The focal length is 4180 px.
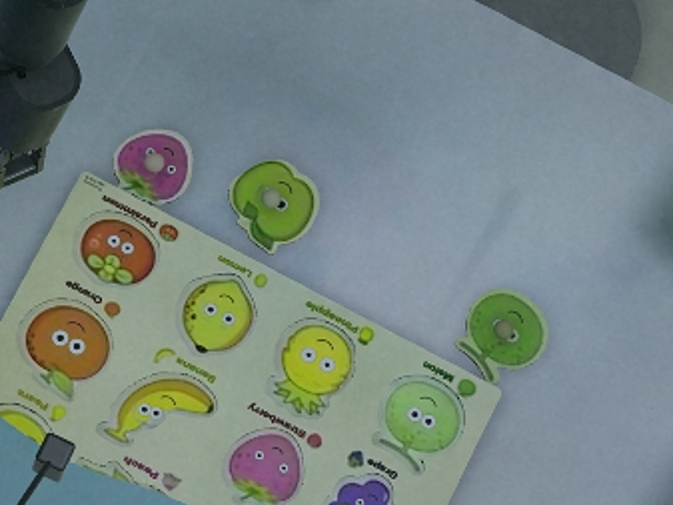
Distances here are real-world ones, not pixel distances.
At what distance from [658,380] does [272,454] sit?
251 mm

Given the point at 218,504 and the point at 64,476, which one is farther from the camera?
the point at 218,504

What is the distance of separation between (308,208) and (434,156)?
0.090 m

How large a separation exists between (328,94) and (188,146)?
98 mm

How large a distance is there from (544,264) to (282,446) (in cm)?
20.7

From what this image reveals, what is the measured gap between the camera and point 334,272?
2.625 meters

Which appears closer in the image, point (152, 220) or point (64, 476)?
point (64, 476)

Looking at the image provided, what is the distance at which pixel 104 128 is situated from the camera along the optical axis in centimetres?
262.9

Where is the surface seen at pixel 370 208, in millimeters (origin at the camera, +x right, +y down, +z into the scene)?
(21, -28, 2640)

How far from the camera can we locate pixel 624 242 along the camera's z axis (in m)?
2.657

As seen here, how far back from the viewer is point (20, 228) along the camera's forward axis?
2.605 m

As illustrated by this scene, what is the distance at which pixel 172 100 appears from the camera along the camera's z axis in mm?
2640

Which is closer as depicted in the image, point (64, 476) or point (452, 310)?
point (64, 476)

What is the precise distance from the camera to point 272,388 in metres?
2.598

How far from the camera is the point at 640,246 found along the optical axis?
8.719 feet

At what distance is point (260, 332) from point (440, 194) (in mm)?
149

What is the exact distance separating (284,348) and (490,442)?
0.141m

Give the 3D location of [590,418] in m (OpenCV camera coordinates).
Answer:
(0.159, 0.104, 2.623)

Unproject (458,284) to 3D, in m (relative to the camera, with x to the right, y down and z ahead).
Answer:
(0.077, 0.020, 2.634)

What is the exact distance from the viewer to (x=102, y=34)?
2645 mm

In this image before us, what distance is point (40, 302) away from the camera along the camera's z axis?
258.7 cm
